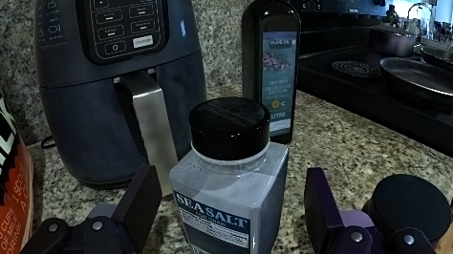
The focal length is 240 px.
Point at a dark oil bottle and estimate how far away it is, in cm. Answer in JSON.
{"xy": [263, 18], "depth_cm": 30.0}
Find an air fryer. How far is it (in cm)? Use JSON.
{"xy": [125, 27], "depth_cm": 22.1}
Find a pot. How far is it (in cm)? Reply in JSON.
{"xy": [379, 45], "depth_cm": 83.8}
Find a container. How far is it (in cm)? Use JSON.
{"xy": [215, 177], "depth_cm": 15.1}
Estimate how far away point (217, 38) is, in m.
0.606
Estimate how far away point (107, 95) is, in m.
0.230
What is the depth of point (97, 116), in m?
0.231
